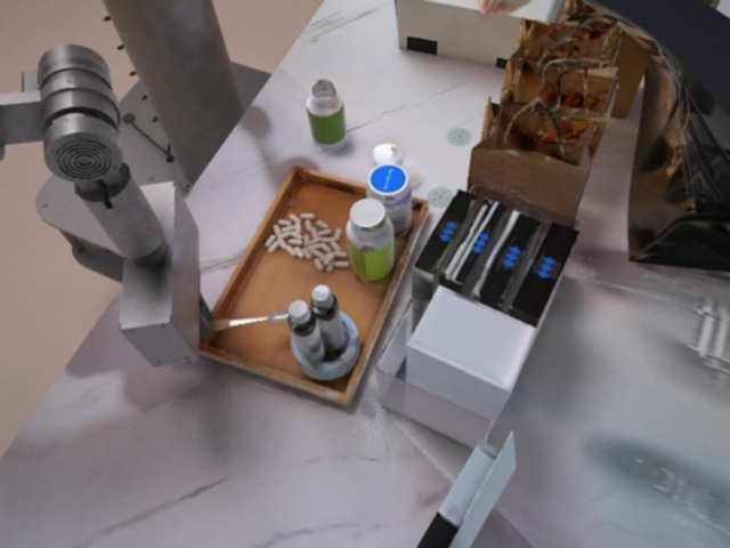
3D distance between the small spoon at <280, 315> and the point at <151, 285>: 18.9 centimeters
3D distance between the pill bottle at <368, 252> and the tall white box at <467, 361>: 22.5 centimeters
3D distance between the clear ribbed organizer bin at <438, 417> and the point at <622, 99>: 52.3 centimeters
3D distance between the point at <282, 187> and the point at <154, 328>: 34.6 centimeters
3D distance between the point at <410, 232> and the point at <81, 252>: 91.2 centimeters
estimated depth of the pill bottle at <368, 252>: 71.1 centimeters
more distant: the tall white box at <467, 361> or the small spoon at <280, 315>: The small spoon
